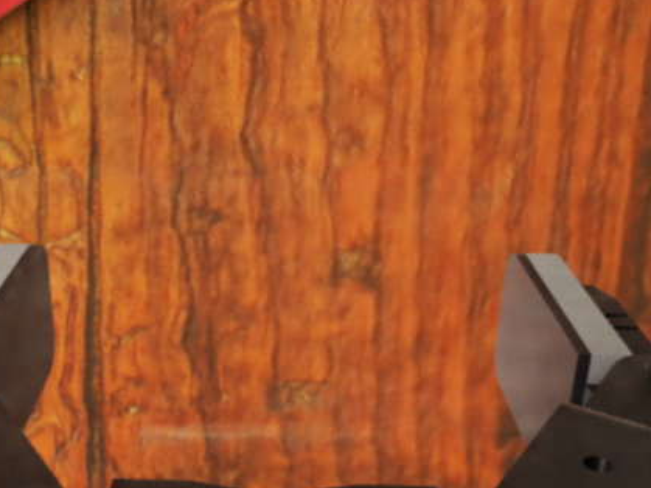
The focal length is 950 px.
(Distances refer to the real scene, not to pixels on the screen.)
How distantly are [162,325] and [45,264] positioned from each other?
1.135 feet

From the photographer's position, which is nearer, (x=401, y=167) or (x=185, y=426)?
(x=401, y=167)

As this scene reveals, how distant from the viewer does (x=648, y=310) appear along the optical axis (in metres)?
0.486

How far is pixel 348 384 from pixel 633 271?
5.96 inches

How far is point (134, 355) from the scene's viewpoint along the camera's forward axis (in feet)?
1.622

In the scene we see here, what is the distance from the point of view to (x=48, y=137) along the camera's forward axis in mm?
453

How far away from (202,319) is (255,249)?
48 millimetres

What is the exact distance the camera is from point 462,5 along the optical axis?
43.4 centimetres

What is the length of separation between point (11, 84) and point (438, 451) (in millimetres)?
288

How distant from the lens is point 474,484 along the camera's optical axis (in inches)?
20.55

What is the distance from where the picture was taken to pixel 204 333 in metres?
0.490

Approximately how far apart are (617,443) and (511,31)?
1.222 ft

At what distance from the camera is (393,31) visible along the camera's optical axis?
1.435ft

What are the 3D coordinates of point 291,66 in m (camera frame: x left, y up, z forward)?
(0.016, 0.081, 0.442)

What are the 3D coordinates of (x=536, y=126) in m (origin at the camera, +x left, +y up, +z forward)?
(-0.097, 0.053, 0.453)

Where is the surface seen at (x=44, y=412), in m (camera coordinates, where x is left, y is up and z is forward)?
(0.153, -0.092, 0.507)

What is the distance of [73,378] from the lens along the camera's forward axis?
1.639ft

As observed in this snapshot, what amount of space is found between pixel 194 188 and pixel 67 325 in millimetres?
102

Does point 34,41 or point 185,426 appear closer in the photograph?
point 34,41

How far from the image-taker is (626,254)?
1.557 ft
